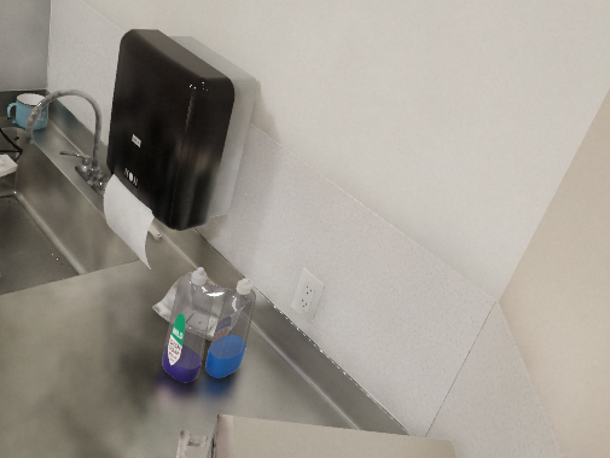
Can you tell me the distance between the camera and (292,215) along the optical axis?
137.3 cm

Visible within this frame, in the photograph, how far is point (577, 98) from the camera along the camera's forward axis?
2.906ft

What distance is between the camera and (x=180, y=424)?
4.087ft

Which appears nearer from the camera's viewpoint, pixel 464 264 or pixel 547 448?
pixel 547 448

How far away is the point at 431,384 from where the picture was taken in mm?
1183

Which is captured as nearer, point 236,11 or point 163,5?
point 236,11

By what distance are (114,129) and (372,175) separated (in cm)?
66.4

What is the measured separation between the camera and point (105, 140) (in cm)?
192.2

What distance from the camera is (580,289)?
2.699 feet

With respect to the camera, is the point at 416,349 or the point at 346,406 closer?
the point at 416,349

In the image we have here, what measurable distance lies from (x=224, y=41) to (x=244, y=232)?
17.72 inches

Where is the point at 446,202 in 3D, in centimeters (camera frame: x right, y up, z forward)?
(24.9, 4.7, 108.4)

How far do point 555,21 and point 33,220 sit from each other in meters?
1.76

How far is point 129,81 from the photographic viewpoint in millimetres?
1381

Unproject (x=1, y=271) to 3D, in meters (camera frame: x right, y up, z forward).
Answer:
(-0.891, -0.124, 1.862)

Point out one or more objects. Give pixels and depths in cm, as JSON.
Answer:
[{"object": "faucet", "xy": [82, 169], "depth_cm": 191.0}, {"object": "dish soap bottle", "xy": [185, 336], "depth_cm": 127.2}, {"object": "towel dispenser", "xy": [166, 116], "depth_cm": 130.7}]

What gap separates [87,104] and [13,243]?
49.0cm

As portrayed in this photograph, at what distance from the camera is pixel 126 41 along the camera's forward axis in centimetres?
138.2
